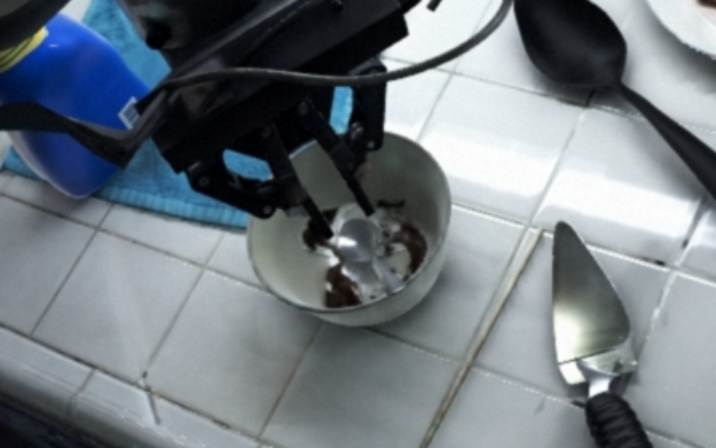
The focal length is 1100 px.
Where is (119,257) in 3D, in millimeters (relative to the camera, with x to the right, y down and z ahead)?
(-191, 27, 879)

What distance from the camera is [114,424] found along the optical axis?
0.798 metres

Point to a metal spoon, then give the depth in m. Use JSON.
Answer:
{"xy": [363, 232], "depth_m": 0.809}

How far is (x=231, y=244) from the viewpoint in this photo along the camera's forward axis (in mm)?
854

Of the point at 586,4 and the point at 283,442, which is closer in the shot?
the point at 283,442

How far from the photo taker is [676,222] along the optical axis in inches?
29.80

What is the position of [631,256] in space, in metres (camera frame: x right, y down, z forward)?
(0.187, 0.022, 0.754)

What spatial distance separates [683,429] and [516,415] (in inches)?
4.13

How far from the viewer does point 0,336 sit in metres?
0.873

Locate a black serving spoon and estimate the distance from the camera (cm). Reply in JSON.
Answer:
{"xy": [564, 47], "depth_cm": 85.1}

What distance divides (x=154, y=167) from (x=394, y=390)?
29.7 centimetres

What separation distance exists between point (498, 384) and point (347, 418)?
0.106m

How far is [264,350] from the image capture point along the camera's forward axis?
0.798 metres

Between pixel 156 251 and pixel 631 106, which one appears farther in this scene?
pixel 156 251

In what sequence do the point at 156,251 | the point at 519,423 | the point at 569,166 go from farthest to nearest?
the point at 156,251 → the point at 569,166 → the point at 519,423

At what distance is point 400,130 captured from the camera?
863 millimetres

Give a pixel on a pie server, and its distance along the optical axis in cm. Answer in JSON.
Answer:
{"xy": [580, 313], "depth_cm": 72.4}

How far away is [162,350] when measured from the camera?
0.823 metres

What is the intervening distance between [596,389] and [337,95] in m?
0.328

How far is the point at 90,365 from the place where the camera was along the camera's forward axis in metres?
0.836
